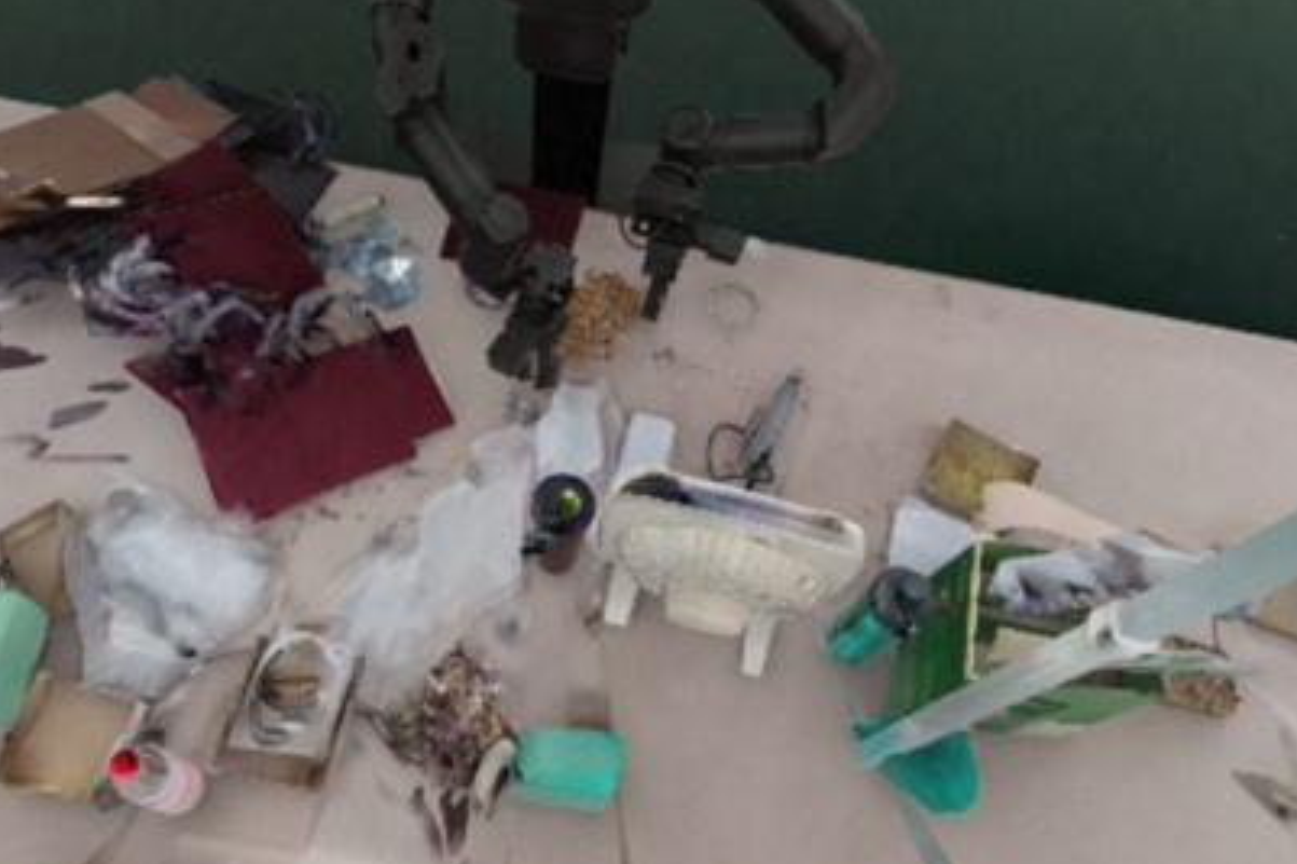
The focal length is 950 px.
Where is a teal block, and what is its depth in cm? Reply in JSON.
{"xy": [587, 781], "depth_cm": 112.8}
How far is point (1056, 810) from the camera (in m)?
1.282
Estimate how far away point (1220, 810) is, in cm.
129.2
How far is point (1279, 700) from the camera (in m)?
1.364
